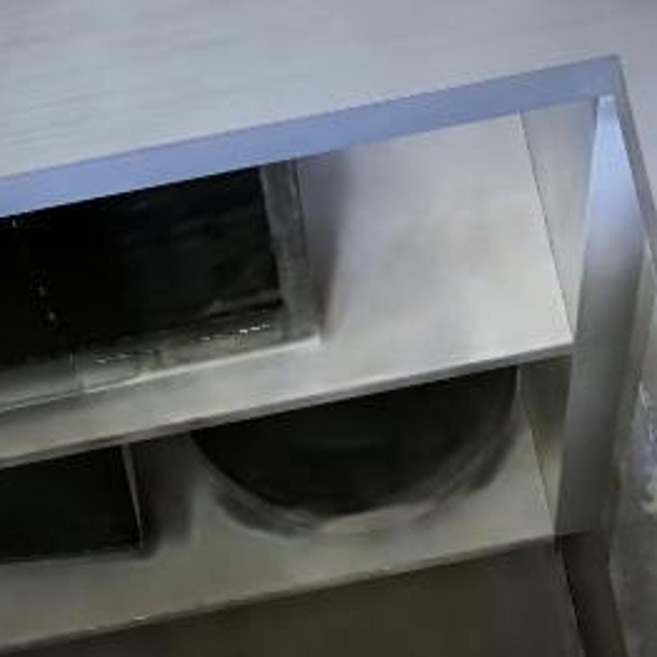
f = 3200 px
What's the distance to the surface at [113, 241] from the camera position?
1.4 meters.

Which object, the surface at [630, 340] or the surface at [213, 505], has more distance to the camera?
The surface at [213, 505].

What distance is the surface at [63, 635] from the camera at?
1.9 meters.

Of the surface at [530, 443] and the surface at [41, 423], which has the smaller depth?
The surface at [41, 423].

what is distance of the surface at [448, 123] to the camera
1.2 meters.

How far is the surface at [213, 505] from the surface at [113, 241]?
0.6 meters.

